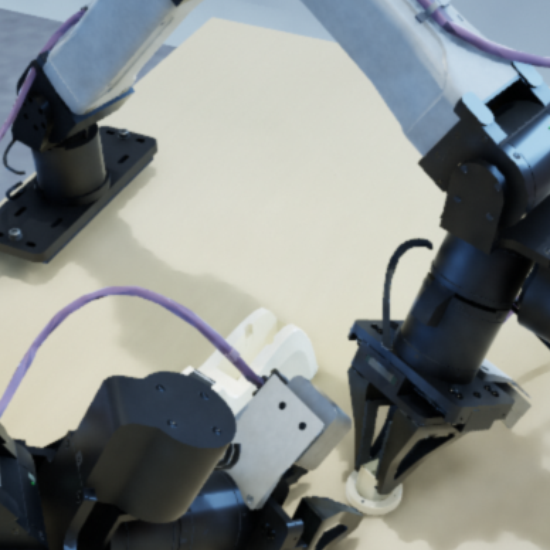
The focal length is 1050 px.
From where this photo was taken, how far away is the surface at (271, 445)? Round it. Write numbers in words. Answer: sixty-two centimetres
Distance from the tape core seen at (379, 506) to the surface at (207, 411)? Round it. Write numbers in words. Answer: twenty-one centimetres
In the actual world, the surface at (333, 80) is how far from the surface at (271, 445)? Round it. Write numbers in words. Answer: sixty-five centimetres
Where along the depth axis is the tape core seen at (379, 506), counting from the camera? Round it. Write numbers in words. Answer: seventy-two centimetres
